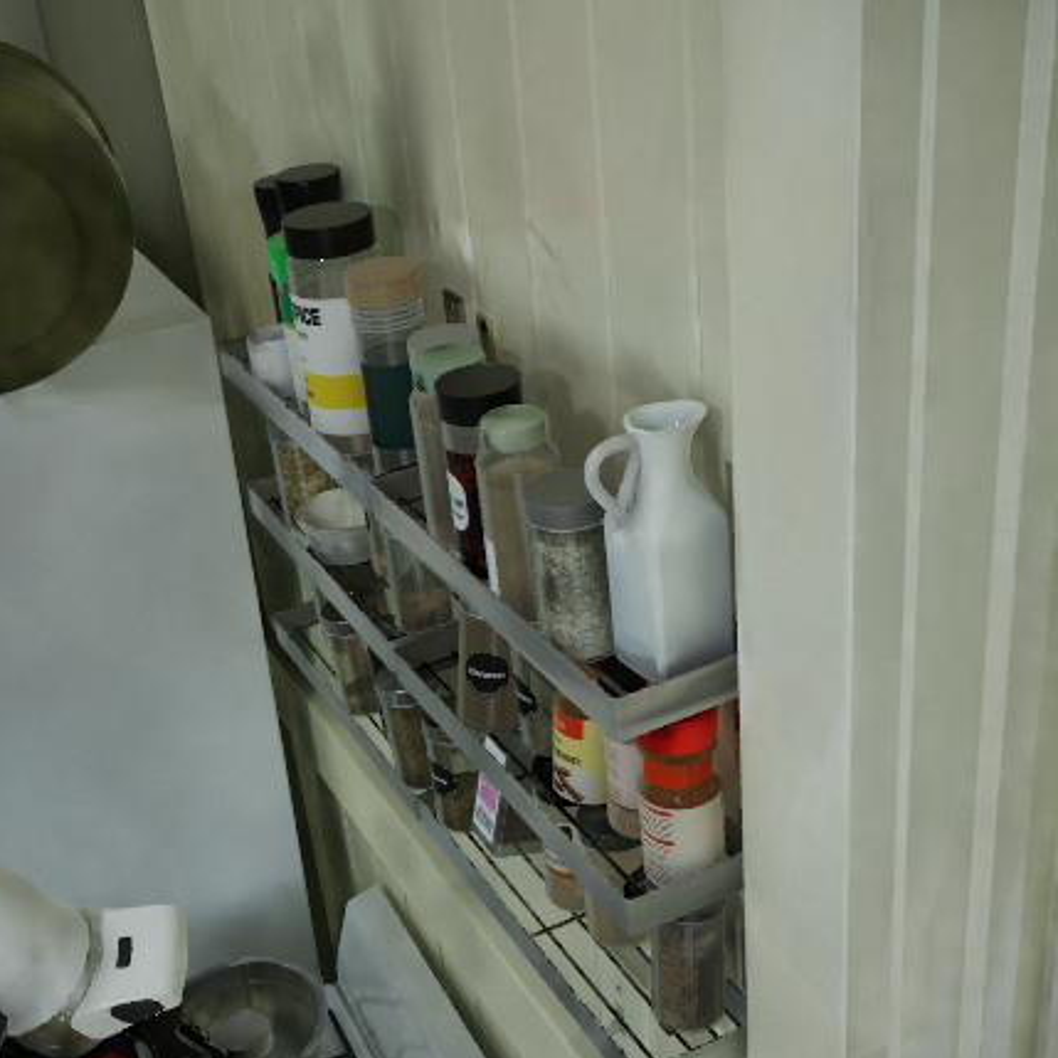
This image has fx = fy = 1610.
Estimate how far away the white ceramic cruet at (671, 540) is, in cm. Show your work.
True size ≈ 6.1 cm
Edges: (606, 552), (729, 530)
Apparent size = √((729 − 606)² + (552 − 530)²) = 125 px
Distance from the camera = focal length × true size ÷ apparent size = 1610 × 6.1 ÷ 125 = 78.6 cm
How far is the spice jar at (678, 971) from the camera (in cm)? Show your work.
True size ≈ 4.2 cm
Edges: (651, 971), (725, 971)
Apparent size = 725 − 651 = 74 px
Distance from the camera = focal length × true size ÷ apparent size = 1610 × 4.2 ÷ 74 = 91.4 cm
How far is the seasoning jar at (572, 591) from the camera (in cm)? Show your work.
True size ≈ 3.8 cm
Edges: (535, 595), (608, 588)
Apparent size = √((608 − 535)² + (595 − 588)²) = 73 px
Distance from the camera = focal length × true size ÷ apparent size = 1610 × 3.8 ÷ 73 = 83.8 cm
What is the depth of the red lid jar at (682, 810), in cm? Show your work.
True size ≈ 4.4 cm
Edges: (639, 814), (722, 808)
Apparent size = √((722 − 639)² + (814 − 808)²) = 83 px
Distance from the camera = focal length × true size ÷ apparent size = 1610 × 4.4 ÷ 83 = 85.3 cm
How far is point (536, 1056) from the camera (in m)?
1.318
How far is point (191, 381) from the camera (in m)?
1.423
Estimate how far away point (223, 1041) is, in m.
1.120
